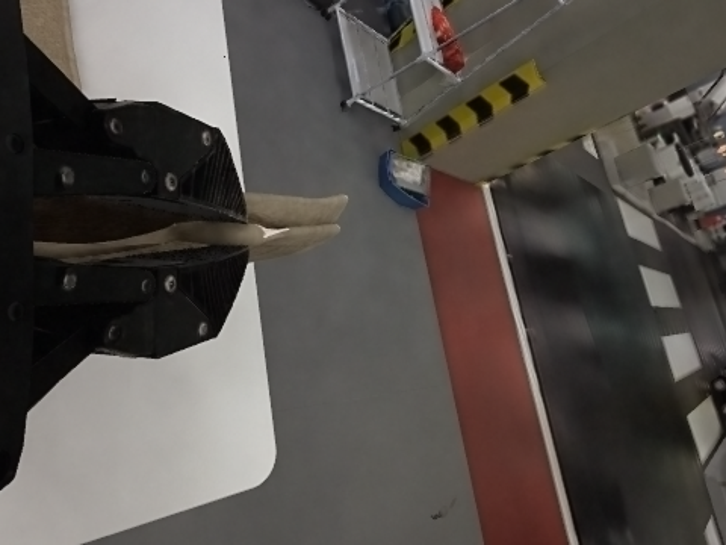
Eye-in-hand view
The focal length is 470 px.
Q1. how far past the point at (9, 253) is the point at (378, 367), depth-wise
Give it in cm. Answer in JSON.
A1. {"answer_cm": 183.5}

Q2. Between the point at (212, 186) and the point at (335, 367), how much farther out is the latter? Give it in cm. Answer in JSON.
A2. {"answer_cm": 158.9}

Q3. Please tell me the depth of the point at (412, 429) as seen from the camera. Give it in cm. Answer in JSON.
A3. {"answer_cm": 193.3}

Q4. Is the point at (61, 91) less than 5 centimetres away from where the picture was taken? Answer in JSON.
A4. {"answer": false}

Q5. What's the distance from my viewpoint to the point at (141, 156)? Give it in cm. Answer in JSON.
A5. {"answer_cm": 12.0}

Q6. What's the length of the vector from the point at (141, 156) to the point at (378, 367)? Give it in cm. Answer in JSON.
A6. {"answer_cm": 183.8}

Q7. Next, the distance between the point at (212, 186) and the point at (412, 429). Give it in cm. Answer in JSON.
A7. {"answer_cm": 191.8}

